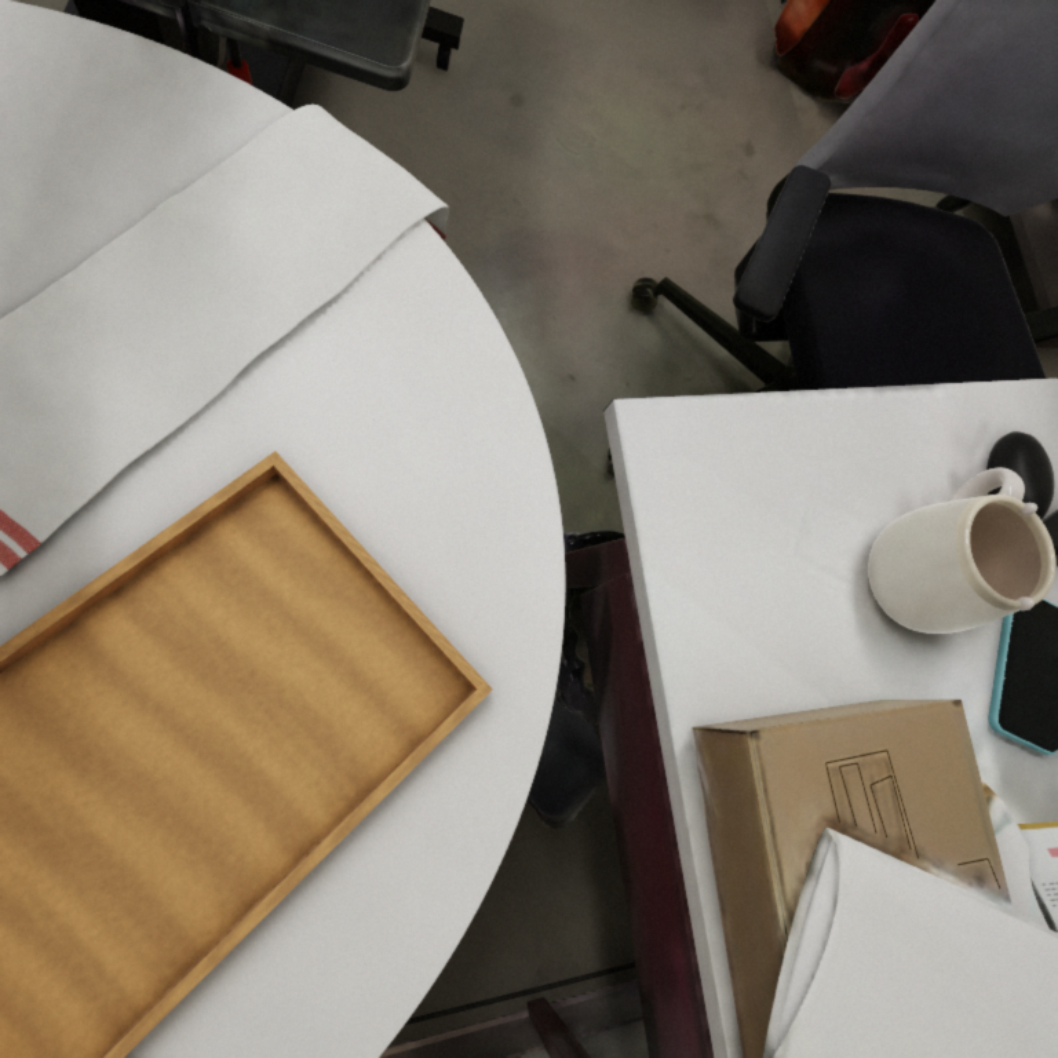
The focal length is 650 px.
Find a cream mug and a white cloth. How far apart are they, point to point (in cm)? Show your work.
Cream mug: pixel (959, 554), depth ≈ 50.1 cm
White cloth: pixel (87, 347), depth ≈ 47.4 cm
Offset in the image plane ≈ 66.8 cm
Depth offset = 50.1 - 47.4 = 2.7 cm
Total distance = √(offset in the image plane² + depth offset²) = √(66.8² + 2.7²) = 66.9 cm
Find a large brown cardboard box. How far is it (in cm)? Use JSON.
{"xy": [936, 805], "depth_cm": 46.1}
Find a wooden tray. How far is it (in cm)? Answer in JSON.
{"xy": [138, 1027], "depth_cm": 36.8}
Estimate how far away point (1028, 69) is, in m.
0.865
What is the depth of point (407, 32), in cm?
59.8
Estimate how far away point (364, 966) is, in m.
0.423
